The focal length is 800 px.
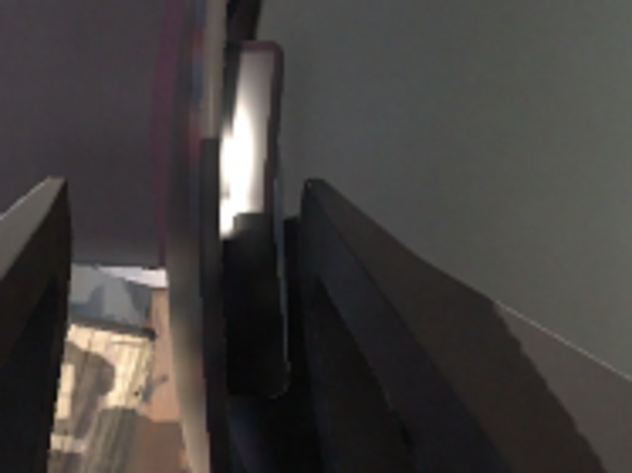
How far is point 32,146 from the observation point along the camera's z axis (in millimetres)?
769

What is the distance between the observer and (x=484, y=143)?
13.0cm

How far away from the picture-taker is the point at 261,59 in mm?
192

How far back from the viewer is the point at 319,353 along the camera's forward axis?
0.364 ft

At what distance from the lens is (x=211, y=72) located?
10.9cm

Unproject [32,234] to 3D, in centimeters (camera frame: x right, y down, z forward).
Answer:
(-3.3, 0.0, 9.0)

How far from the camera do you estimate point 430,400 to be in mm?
69

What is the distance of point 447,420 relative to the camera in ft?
0.216

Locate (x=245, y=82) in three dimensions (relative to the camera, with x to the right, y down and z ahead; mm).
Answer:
(-18, -38, 192)

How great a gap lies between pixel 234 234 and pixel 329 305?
0.081 m

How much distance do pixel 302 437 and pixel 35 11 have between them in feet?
2.265

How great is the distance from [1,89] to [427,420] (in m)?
0.767

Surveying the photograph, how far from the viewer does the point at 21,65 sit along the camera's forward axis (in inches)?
29.58

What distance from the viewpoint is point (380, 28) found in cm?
15.8

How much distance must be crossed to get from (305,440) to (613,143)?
0.113 meters

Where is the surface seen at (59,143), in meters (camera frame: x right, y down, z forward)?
(-0.262, -0.094, 0.775)
